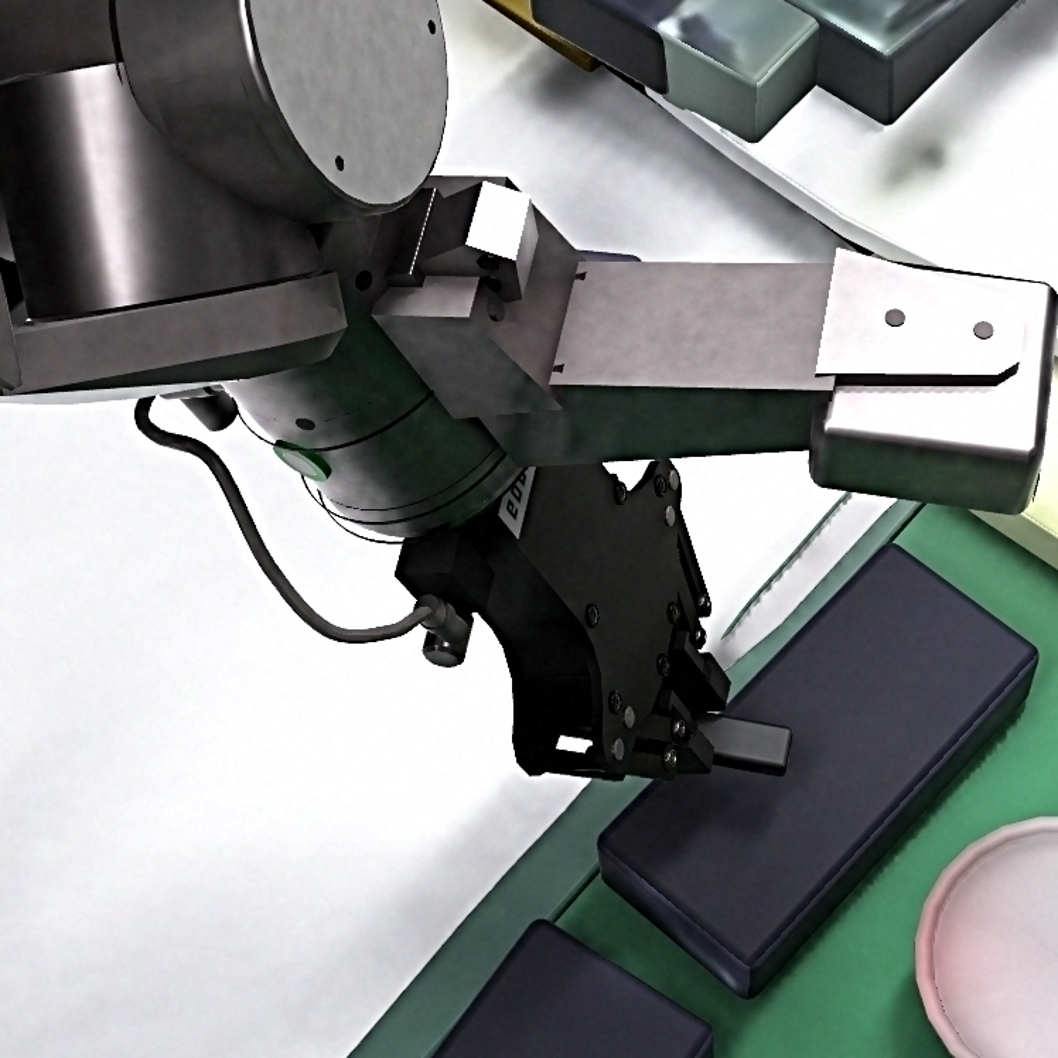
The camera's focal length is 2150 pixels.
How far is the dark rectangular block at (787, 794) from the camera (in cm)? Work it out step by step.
Physical size ≈ 14.1 cm
Endpoints: (663, 932), (968, 595)
Size in the image = √((968 − 663)² + (932 − 595)²) = 455 px
Depth = focal length × physical size ÷ size in the image = 2150 × 14.1 ÷ 455 = 66.6 cm
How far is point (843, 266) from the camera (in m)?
0.441
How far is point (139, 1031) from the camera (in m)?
0.630
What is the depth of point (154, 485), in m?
0.719
